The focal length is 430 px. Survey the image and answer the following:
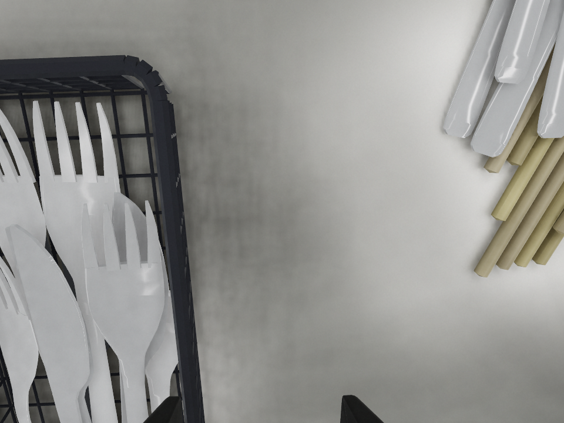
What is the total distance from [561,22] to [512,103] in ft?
0.088

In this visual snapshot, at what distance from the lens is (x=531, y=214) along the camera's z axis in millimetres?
168

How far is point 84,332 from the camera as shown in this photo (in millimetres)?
150

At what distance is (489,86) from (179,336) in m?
0.131

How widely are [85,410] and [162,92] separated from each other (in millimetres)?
141

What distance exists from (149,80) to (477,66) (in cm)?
11.2

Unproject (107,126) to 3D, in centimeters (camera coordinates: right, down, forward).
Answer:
(-5.6, -2.7, 13.2)

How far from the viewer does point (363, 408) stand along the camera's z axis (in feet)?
0.303

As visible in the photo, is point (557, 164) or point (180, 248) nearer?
point (180, 248)

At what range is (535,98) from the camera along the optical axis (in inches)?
6.02

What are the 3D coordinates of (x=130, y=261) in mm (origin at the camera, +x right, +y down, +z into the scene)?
(-53, 17, 146)

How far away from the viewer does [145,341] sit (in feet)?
0.518

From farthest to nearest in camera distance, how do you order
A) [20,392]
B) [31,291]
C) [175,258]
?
[20,392] → [31,291] → [175,258]

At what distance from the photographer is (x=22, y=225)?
0.482ft

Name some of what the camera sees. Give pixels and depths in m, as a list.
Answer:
- white knife (44,274): 0.140 m

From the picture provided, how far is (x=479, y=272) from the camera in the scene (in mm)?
174

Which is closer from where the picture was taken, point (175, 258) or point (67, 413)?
point (175, 258)

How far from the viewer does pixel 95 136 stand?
0.473 ft
